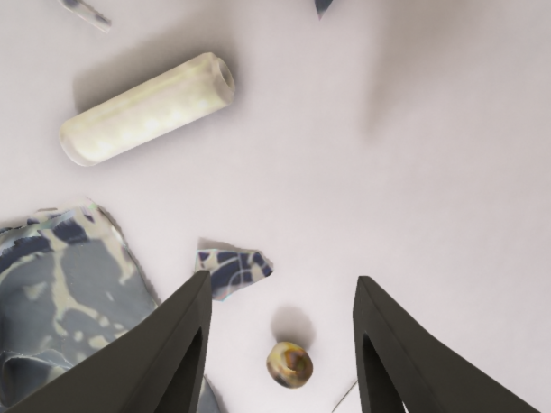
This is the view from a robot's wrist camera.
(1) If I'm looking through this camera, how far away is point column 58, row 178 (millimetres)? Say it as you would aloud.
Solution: One hundred fifty-eight millimetres
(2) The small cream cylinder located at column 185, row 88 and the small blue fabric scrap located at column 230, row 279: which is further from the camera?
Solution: The small blue fabric scrap
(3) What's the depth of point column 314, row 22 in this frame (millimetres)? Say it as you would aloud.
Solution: One hundred twenty-four millimetres
